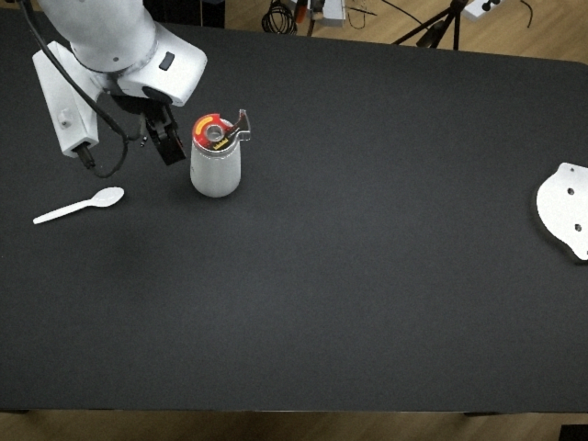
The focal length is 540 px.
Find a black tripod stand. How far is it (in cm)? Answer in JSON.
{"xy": [454, 8], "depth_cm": 149.3}
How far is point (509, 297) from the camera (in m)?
0.923
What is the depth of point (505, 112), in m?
1.063
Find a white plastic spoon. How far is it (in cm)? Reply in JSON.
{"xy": [116, 193], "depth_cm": 88.9}
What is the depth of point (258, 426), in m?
1.496
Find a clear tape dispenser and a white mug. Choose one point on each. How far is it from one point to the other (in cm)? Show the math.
Clear tape dispenser: pixel (232, 134), depth ~ 80.0 cm
White mug: pixel (208, 175), depth ~ 84.9 cm
Offset across the image ~ 7.2 cm
Depth offset = 84.9 - 80.0 = 4.9 cm
Total distance = sqrt(offset across the image**2 + depth offset**2) = sqrt(7.2**2 + 4.9**2) = 8.7 cm
